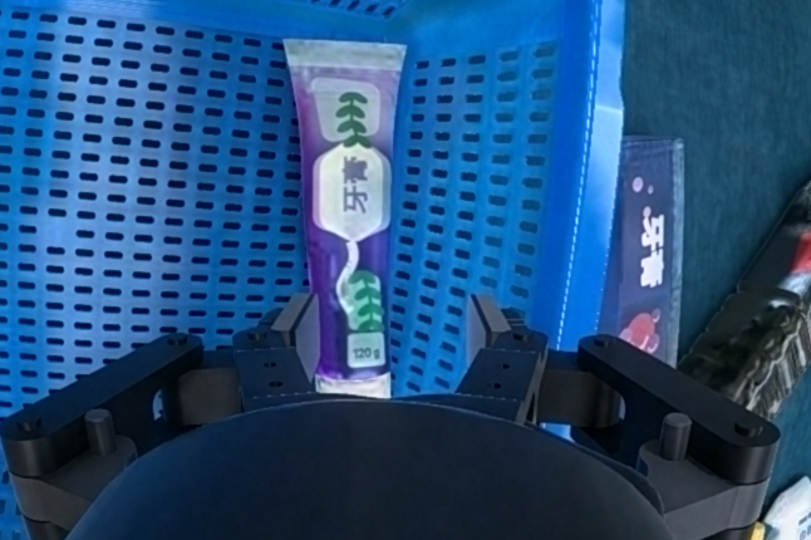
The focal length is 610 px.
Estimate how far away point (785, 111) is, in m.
0.41
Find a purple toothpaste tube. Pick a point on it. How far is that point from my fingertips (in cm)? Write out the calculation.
Where the fingertips would meet: at (392, 330), depth ~ 18.0 cm
Purple toothpaste tube: at (354, 312), depth ~ 23.7 cm
Ahead = object depth - fingertip depth = 23.7 - 18.0 = 5.7 cm
Right of the fingertips ~ -1.6 cm
Down from the fingertips ~ 0.6 cm
Distance = sqrt(ahead**2 + right**2 + down**2) = sqrt(5.7**2 + (-1.6)**2 + 0.6**2) = 6.0 cm
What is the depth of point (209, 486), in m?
0.04
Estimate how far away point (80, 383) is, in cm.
10.6
